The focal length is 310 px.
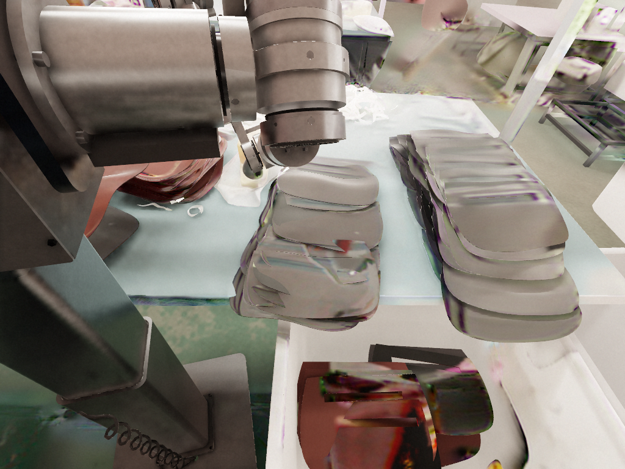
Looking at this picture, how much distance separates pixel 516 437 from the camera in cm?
84.1

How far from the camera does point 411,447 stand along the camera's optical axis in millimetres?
683

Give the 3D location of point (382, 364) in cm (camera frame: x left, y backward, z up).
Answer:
(-19.0, -82.7, -34.9)

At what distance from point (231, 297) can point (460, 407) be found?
0.64m

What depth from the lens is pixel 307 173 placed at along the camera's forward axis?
40.48 inches

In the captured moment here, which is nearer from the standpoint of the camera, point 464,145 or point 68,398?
point 68,398

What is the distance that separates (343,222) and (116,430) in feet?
2.27

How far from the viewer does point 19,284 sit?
1.152 feet

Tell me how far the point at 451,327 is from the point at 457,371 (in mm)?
249

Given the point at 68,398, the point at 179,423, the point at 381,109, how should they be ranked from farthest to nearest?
the point at 381,109 → the point at 179,423 → the point at 68,398

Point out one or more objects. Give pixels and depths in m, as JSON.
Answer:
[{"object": "grey panel", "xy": [320, 282], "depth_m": 0.735}, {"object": "reddish-brown rounded panel", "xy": [321, 427], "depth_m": 0.728}]

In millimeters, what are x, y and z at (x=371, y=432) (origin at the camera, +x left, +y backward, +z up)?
(-134, -698, -450)

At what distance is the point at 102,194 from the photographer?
24.58 inches

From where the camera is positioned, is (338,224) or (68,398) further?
(338,224)

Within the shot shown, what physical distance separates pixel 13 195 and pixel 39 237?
0.170 feet

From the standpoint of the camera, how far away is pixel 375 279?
2.455 feet

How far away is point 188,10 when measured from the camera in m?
0.27

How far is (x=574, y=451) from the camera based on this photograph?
2.287ft
